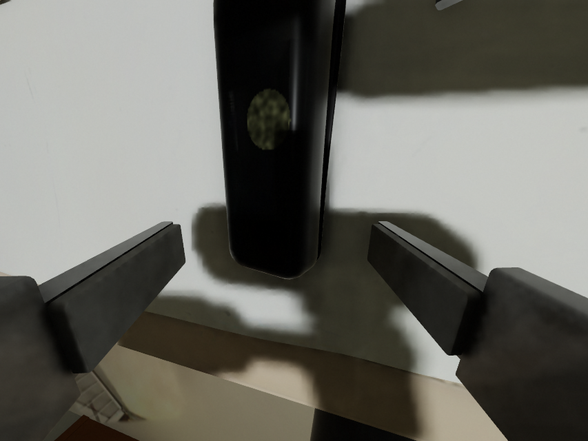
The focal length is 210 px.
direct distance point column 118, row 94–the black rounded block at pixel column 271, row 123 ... 15 centimetres
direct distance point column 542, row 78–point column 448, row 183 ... 6 centimetres
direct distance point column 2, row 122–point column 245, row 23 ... 27 centimetres
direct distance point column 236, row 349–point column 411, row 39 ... 24 centimetres
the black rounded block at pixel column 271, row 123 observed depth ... 9 centimetres
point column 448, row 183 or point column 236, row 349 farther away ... Point column 236, row 349
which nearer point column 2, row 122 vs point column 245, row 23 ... Point column 245, row 23
